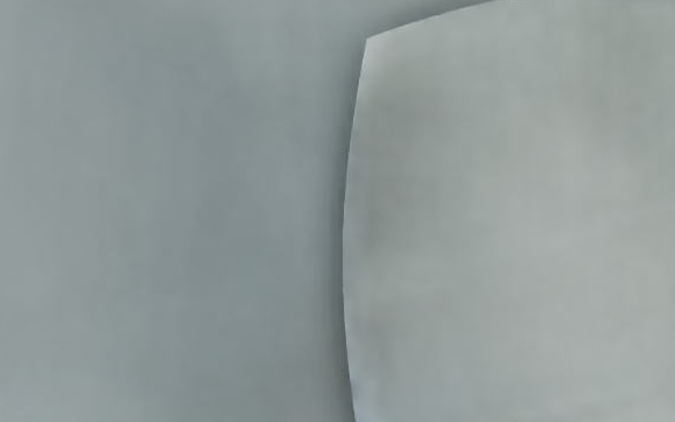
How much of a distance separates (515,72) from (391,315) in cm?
4.5

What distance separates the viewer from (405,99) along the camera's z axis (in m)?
0.19

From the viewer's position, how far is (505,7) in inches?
7.65

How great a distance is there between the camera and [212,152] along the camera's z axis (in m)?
0.21

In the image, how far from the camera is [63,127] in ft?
0.68

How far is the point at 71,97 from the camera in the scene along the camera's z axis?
0.21 m

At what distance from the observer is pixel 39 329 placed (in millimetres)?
197

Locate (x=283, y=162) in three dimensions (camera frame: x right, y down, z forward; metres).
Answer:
(-0.009, -0.008, 0.209)

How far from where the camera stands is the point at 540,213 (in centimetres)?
19.8

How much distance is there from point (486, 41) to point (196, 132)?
0.05 m

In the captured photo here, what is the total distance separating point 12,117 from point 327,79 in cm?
5.4

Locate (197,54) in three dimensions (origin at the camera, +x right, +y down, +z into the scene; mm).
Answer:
(-24, -27, 214)

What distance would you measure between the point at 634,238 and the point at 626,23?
0.118 ft

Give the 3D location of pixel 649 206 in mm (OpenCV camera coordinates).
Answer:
(53, -1, 201)

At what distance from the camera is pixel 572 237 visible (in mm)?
198

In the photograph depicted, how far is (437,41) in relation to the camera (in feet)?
0.63

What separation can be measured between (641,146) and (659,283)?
2.4cm

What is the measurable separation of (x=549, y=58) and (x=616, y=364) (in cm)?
5.2
